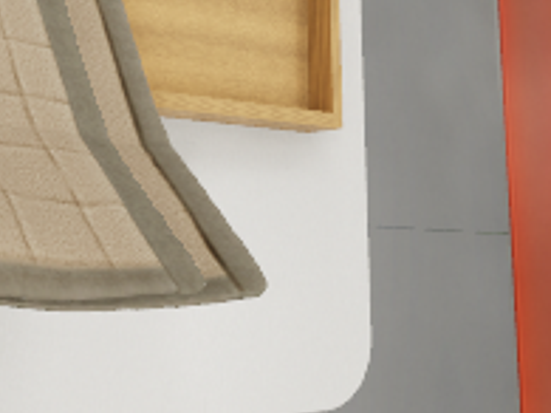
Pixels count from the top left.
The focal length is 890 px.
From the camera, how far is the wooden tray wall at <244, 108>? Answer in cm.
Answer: 46.1 cm
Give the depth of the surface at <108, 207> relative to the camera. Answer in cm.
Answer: 32.3 cm
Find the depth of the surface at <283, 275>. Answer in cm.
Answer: 51.2 cm
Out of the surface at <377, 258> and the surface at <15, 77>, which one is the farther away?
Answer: the surface at <377, 258>
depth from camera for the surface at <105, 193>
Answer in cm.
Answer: 32.8 cm
